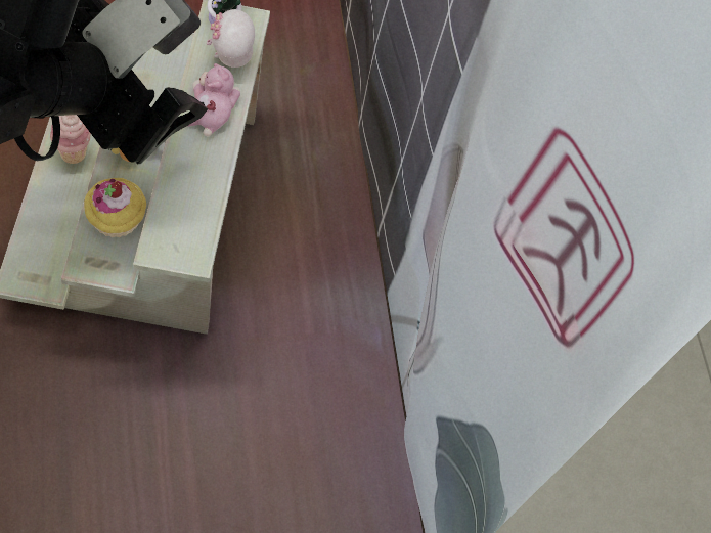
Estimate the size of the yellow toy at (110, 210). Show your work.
True span ≈ 5.3 cm
Opposite edges: (94, 227), (136, 185)
Span in the image = √((136 - 94)² + (227 - 185)²) = 59 px
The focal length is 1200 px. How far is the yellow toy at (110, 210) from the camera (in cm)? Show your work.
Depth = focal length × true span / span in the image = 1200 × 5.3 / 59 = 107.8 cm
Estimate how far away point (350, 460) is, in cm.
114.1
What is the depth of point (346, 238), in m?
1.253
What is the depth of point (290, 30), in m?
1.369
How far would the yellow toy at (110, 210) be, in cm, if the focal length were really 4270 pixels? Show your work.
Depth = focal length × true span / span in the image = 4270 × 5.3 / 59 = 383.6 cm
